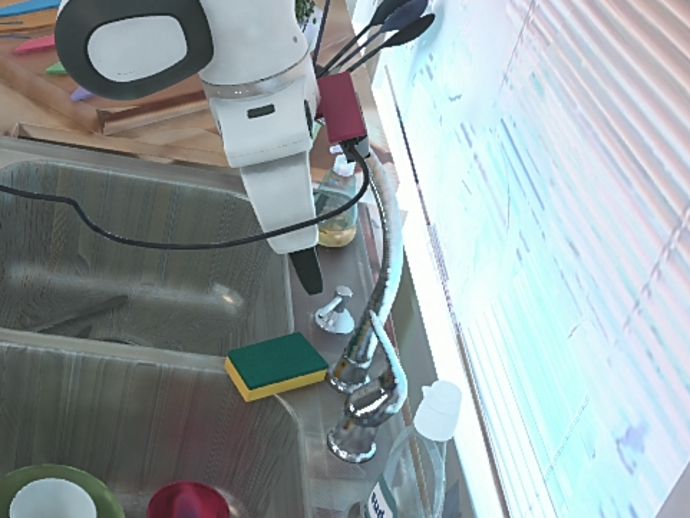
> What's the distance from my viewpoint to the faucet spout at [359, 349]?
[1] 104.3 cm [2] 70.2 cm [3] 47.3 cm
1
> What's the camera depth reading for the faucet handle at [389, 389]?
[1] 144.9 cm [2] 341.1 cm [3] 222.3 cm [4] 94.4 cm
4
> I'd like the distance from the camera to the dish soap bottle at [422, 475].
[1] 72.0 cm [2] 140.5 cm
1
> How much farther into the scene does the silver utensil at [111, 302] lie than the spot at [45, 353]?
[1] 37.4 cm [2] 20.4 cm
1
